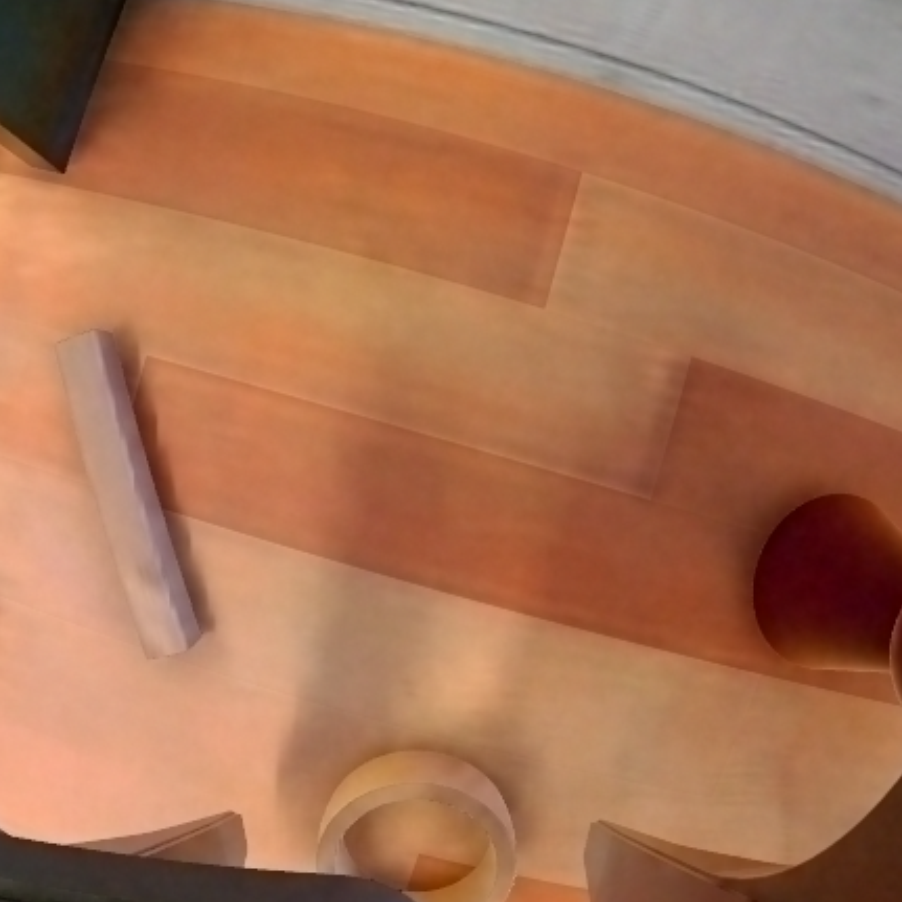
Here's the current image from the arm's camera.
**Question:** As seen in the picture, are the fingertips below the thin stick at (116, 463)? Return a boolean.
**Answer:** True.

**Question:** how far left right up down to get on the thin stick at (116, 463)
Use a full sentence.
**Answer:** The sideways and vertical offset from the gripper's axis to the thin stick at (116, 463) is 59 millimeters to the left and 65 millimeters up.

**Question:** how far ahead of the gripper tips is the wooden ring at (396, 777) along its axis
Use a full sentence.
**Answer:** The axial distance from the jaws to the wooden ring at (396, 777) is 8 millimeters.

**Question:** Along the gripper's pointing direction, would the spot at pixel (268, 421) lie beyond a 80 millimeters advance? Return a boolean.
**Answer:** false

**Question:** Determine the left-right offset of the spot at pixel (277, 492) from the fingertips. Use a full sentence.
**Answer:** The lateral shift required before the jaws line up with the spot at pixel (277, 492) is 29 millimeters to the left.

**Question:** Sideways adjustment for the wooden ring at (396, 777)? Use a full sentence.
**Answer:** Centering the tool tip on the wooden ring at (396, 777) calls for a sideways translation of 4 millimeters to the left.

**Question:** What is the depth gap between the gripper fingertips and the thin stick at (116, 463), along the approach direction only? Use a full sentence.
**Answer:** The approach-axis offset between the TCP and the thin stick at (116, 463) is 32 millimeters.

